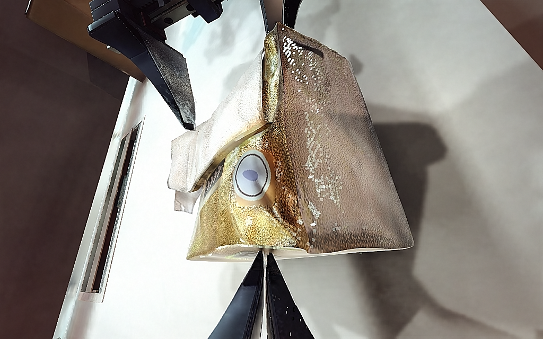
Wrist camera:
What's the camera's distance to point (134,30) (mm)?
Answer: 131mm
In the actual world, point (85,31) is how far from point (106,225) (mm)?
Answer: 466mm
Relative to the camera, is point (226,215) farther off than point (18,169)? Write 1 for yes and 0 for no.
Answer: 0
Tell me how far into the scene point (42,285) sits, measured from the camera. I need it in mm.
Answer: 384mm
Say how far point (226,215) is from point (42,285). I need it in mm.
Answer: 548mm
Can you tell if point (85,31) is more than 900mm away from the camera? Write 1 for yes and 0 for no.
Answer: 0
